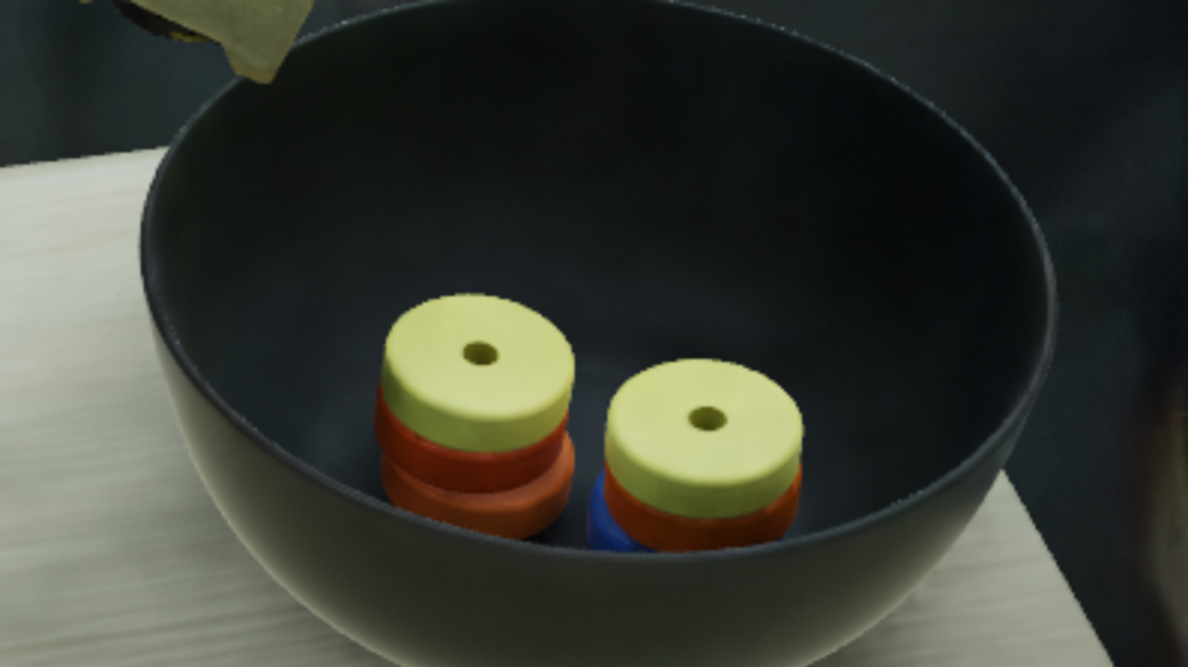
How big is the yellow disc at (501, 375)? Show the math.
Physical size ≈ 3.7 cm
Edges: (380, 375), (574, 375)
Size in pixels = 574 - 380 = 194 px
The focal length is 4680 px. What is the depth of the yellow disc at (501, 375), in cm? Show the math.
Distance = focal length × physical size / size in pixels = 4680 × 3.7 / 194 = 89.3 cm
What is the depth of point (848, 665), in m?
0.887
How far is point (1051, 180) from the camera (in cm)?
124.8
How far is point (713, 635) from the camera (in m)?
0.826
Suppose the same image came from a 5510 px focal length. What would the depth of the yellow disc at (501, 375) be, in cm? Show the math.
Distance = focal length × physical size / size in pixels = 5510 × 3.7 / 194 = 105.1 cm
